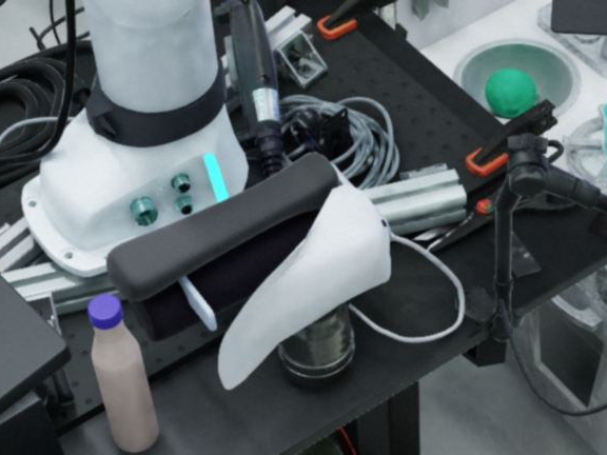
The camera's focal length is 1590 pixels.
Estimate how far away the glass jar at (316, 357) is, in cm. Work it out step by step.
Actual size ≈ 7.3 cm
Edge pixels: (288, 375), (353, 334)
Size in pixels = √((353 − 288)² + (375 − 334)²) = 77 px
Distance from the camera = focal length × actual size ÷ size in pixels = 1590 × 7.3 ÷ 77 = 150.7 cm
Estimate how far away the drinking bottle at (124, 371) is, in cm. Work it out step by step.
Actual size ≈ 4.1 cm
Edge pixels: (97, 379), (144, 367)
Size in pixels = √((144 − 97)² + (379 − 367)²) = 49 px
Distance from the camera = focal length × actual size ÷ size in pixels = 1590 × 4.1 ÷ 49 = 133.0 cm
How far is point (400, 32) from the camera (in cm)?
183.2
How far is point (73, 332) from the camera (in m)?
1.526
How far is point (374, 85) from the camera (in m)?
1.715
